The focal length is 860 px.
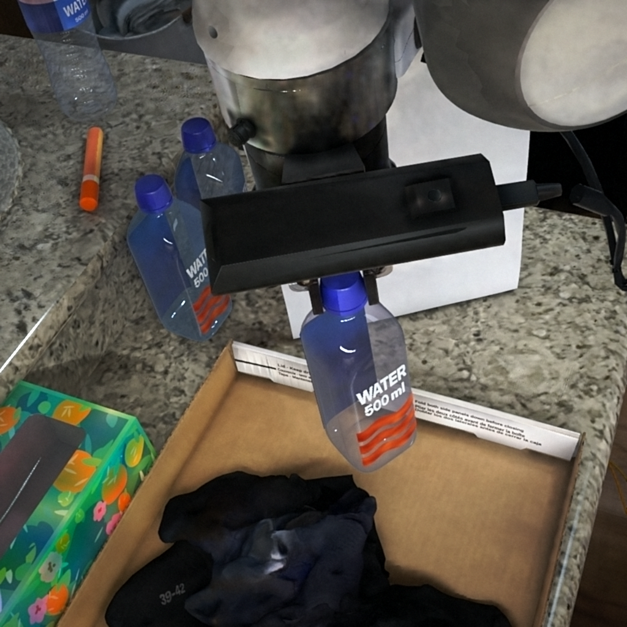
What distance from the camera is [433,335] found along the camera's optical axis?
828 millimetres

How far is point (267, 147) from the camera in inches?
15.73

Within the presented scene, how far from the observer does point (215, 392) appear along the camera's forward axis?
783 millimetres

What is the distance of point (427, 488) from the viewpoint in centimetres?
71.4

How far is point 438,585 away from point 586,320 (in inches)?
12.09

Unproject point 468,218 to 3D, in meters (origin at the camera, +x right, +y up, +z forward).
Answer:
(0.067, 0.041, 0.371)

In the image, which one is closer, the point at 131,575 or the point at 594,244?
the point at 131,575

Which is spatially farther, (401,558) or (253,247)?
(401,558)

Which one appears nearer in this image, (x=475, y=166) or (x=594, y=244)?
(x=475, y=166)

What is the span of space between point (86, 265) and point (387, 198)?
47.0 centimetres

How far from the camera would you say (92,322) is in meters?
0.823

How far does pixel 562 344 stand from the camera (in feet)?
2.643

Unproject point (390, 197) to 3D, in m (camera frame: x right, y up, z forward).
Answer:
(0.034, 0.051, 0.376)

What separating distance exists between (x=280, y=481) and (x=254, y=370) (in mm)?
139

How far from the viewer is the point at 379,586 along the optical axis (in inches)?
24.89

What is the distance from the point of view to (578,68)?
26.6cm

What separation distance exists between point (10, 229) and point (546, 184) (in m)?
0.586
